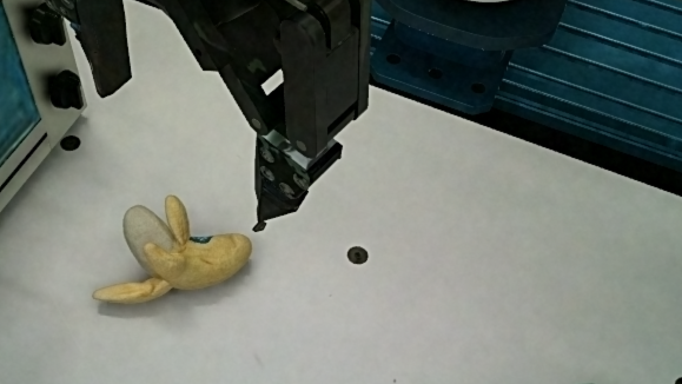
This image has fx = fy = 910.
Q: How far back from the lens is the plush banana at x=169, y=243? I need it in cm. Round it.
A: 76
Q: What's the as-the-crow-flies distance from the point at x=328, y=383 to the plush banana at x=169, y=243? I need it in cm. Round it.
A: 18
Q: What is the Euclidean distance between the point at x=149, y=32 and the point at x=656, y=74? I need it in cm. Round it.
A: 56
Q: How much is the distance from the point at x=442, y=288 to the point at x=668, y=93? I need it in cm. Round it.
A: 38
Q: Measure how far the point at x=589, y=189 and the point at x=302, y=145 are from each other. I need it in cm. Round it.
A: 67
